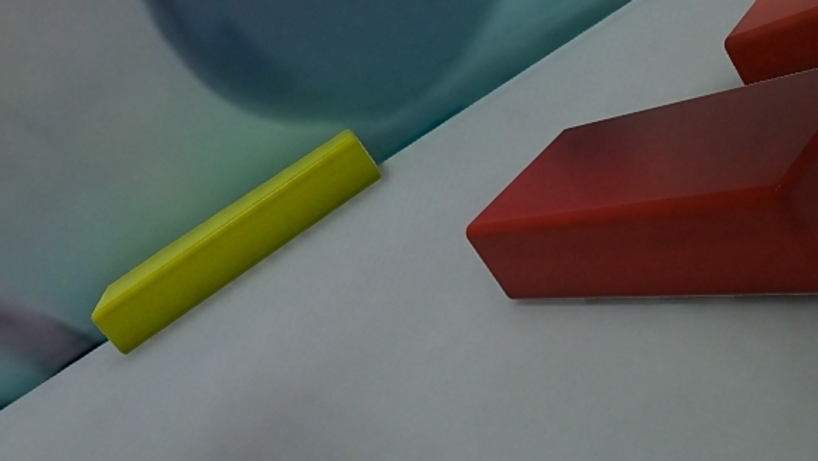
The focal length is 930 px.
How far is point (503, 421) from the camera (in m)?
0.122
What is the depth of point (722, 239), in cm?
10.9
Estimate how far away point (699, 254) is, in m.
0.113
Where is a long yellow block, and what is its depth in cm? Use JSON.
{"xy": [190, 256], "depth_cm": 26.6}
